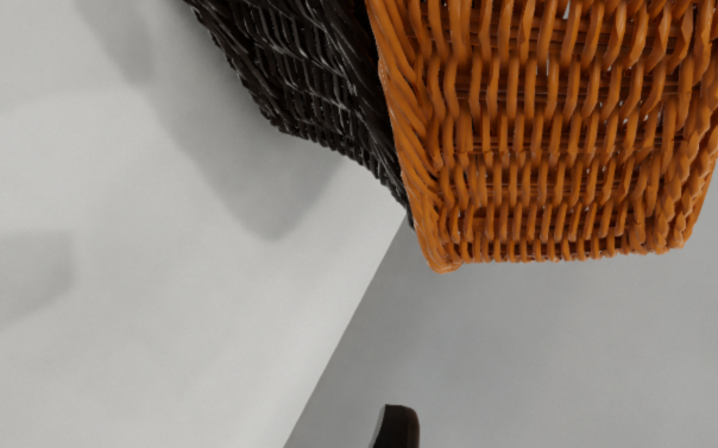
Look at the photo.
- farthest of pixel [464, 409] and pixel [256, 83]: pixel [464, 409]
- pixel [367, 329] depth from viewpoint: 17.6 in
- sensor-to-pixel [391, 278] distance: 18.4 in
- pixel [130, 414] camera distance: 10.6 in
